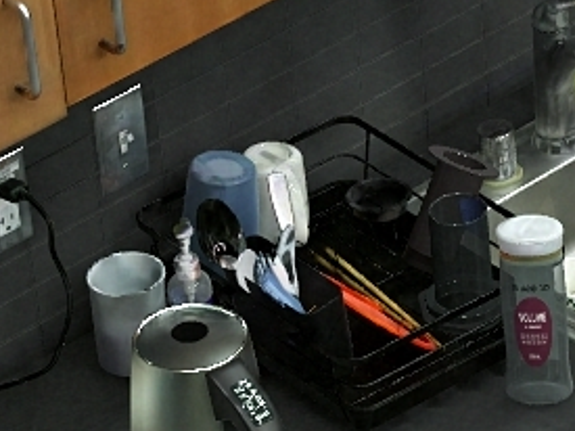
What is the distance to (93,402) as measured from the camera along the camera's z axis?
4545 mm

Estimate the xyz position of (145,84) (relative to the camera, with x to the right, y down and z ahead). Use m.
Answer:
(-0.154, -0.142, 4.578)

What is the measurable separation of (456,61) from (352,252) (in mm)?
324

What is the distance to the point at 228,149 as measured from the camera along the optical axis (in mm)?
4706

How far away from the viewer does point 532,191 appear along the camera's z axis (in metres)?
4.842

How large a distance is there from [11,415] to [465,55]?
751 mm

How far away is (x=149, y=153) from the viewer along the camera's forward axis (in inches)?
181.95

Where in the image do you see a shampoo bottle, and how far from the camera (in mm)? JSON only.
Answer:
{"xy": [534, 339], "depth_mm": 4426}

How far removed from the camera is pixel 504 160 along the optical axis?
15.822 feet

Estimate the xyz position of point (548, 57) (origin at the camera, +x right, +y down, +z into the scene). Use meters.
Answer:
(0.298, -0.180, 4.819)

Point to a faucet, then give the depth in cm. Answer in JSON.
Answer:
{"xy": [563, 49], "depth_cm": 477.5}

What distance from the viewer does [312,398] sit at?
14.725 ft

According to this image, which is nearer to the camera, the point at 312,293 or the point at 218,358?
the point at 218,358

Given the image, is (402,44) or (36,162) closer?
(36,162)

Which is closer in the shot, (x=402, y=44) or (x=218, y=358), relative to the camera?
(x=218, y=358)

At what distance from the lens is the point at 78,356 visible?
15.160 ft

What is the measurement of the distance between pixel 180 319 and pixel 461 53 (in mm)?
805

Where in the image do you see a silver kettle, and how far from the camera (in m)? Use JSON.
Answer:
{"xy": [210, 409], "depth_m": 4.188}

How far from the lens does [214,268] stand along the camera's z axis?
4.615 m

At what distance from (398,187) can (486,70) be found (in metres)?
0.327
